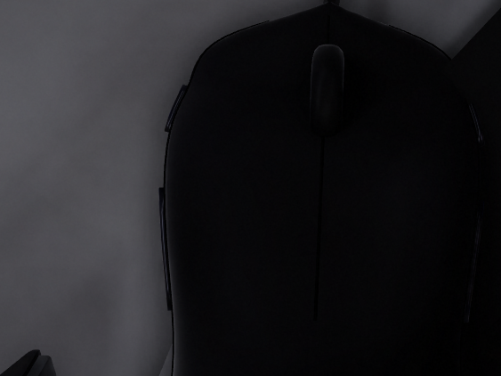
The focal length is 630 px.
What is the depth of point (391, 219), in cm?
11.3
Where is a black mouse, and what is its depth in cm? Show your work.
Location: (319, 125)
Edges: (165, 292), (473, 286)
Span in pixels = √((473 − 165)² + (292 − 286)²) = 308 px
Physical span ≈ 5.9 cm
Depth = focal length × physical span / span in pixels = 630 × 5.9 / 308 = 12.1 cm
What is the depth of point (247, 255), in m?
0.112
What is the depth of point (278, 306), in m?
0.109
